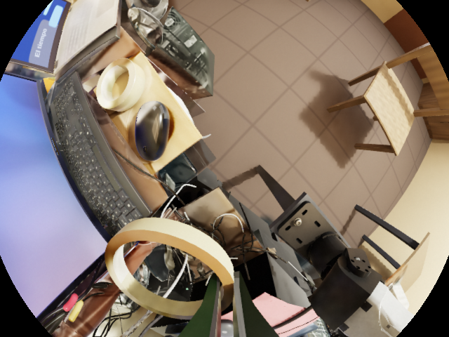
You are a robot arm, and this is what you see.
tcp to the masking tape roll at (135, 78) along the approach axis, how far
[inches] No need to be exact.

7 inches in the pointing direction.

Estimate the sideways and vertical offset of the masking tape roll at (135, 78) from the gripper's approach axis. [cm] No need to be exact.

Move 16 centimeters to the left and 21 centimeters up.

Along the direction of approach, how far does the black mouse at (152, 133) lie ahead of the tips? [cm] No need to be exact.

About 18 centimeters.

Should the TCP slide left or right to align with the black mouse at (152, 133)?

Left.

